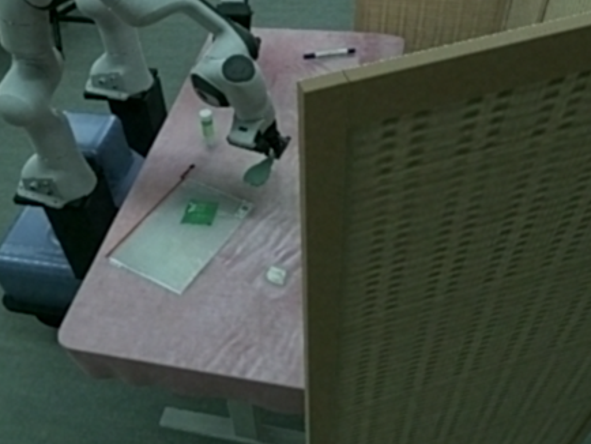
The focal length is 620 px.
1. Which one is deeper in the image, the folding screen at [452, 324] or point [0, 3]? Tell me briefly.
Point [0, 3], I'd say.
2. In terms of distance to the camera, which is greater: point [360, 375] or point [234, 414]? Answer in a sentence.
Point [234, 414] is more distant.
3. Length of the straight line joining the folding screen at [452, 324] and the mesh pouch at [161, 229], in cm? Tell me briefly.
Somewhere around 106.4 centimetres.
